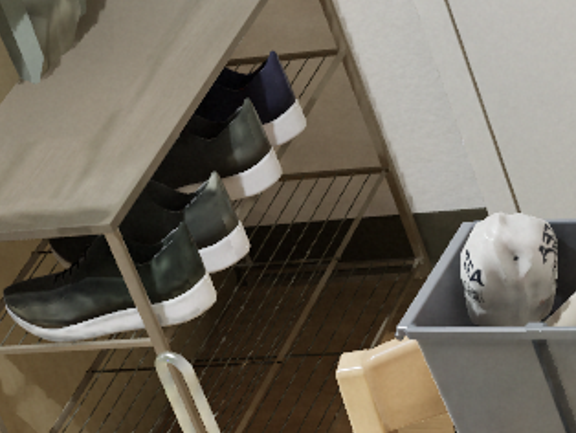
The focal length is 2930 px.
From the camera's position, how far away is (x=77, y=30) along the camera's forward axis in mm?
4097

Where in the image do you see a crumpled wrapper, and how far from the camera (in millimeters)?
[499, 266], 2215 millimeters

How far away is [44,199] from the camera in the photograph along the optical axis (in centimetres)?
371.1

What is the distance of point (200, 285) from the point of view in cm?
370.9

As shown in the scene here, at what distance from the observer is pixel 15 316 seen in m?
3.804

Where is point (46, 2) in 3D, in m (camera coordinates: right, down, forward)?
(-0.328, -0.291, 3.989)

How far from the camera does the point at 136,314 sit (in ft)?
12.249

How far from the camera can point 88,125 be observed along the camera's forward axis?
3.841m

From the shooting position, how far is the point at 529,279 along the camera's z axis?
2.220 meters

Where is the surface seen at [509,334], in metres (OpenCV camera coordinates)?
(0.162, 0.087, 2.149)

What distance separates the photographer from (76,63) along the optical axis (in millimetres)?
4010
